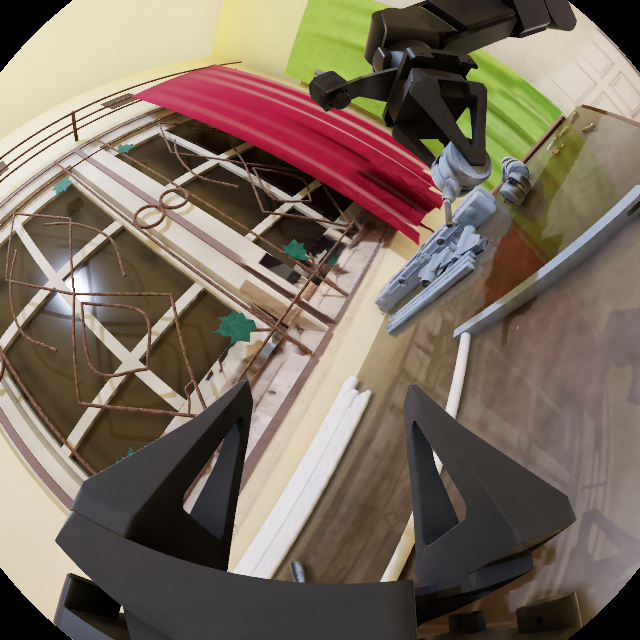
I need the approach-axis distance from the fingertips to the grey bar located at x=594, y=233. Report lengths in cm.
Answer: Roughly 9.5 centimetres
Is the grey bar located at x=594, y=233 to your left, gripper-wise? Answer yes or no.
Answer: No
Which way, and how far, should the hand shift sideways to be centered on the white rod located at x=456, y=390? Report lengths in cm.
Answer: 12.9 centimetres right
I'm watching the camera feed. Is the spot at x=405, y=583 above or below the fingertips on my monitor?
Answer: Below
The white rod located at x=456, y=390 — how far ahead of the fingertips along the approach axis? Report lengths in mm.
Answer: Roughly 103 millimetres
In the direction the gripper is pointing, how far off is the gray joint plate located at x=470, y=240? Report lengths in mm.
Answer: Roughly 368 millimetres
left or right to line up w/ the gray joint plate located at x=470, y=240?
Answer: Right
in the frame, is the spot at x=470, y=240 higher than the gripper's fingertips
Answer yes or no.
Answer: Yes
